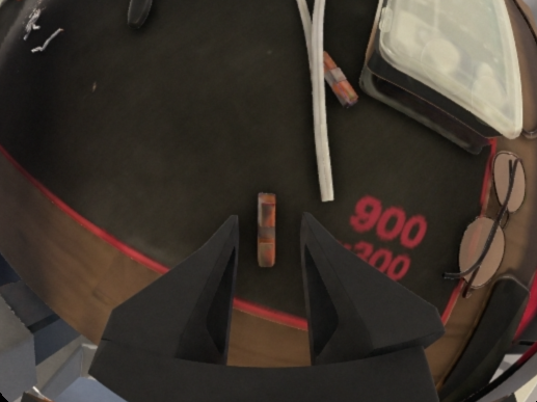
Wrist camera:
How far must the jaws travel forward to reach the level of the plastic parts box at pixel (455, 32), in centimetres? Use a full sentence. The axial distance from the jaws to the plastic parts box at pixel (455, 32) is 3.5 cm.
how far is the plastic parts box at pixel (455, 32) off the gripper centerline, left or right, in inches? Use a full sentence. The left/right displacement of the plastic parts box at pixel (455, 32) relative to the tool tip is 4.1 in to the right.
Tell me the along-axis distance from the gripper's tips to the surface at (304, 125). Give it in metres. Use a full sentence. The forward distance from the fingertips along the approach axis to the surface at (304, 125) is 0.044 m.
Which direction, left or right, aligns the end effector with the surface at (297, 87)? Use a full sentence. In the photo, the surface at (297, 87) is found to the right of the gripper.
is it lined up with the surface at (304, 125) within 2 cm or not No
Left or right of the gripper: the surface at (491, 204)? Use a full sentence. The side of the gripper that the surface at (491, 204) is on is the right.
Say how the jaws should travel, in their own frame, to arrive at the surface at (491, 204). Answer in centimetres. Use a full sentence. Measured from the fingertips in gripper coordinates, the surface at (491, 204) lies 17.4 cm to the right, 1.3 cm down and 1.6 cm forward.
